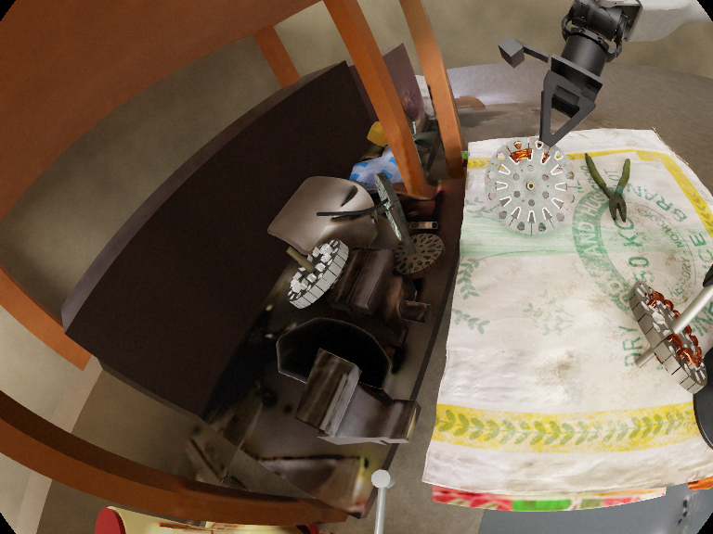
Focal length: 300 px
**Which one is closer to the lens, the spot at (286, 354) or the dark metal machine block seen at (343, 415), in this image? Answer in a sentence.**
Of the spot at (286, 354) and the dark metal machine block seen at (343, 415), the camera is closer to the dark metal machine block seen at (343, 415).

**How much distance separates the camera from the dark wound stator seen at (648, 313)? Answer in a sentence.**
Seen from the camera, the dark wound stator seen at (648, 313) lies at a depth of 0.153m.

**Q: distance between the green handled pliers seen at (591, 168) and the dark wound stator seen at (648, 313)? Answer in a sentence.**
The direct distance between the green handled pliers seen at (591, 168) and the dark wound stator seen at (648, 313) works out to 0.320m.

